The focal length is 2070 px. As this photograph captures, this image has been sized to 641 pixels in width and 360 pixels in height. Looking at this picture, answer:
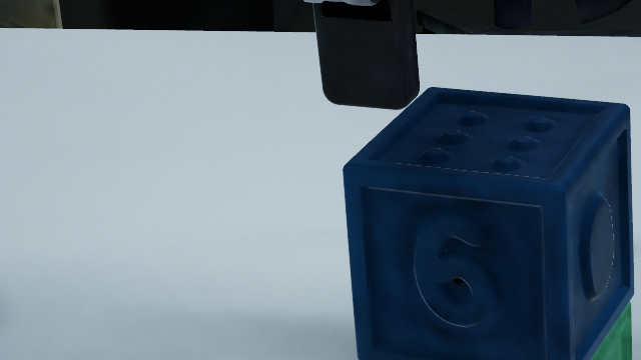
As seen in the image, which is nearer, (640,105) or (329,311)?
(329,311)

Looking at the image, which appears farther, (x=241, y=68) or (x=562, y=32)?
(x=562, y=32)

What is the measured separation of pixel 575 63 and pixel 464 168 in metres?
0.358

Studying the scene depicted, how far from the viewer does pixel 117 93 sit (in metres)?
0.838

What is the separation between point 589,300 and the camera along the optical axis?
0.498 meters

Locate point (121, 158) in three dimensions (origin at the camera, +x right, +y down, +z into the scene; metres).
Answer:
(-0.074, -0.008, 0.775)

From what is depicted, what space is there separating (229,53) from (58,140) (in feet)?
0.346

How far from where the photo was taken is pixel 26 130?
80.8 cm

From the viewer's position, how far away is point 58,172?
2.518 feet

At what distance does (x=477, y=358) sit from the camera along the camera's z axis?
1.620ft

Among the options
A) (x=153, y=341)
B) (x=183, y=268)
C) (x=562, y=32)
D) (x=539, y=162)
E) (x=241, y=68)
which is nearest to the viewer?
(x=539, y=162)

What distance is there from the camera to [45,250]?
705mm

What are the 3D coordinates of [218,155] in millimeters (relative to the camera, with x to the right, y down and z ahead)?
(-38, -9, 771)

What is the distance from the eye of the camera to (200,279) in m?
0.676

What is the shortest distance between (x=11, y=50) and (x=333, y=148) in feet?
0.633

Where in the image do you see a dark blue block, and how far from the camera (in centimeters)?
(466, 234), 47.9 centimeters

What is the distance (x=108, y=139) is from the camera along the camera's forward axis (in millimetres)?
794

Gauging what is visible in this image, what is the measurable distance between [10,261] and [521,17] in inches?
65.91
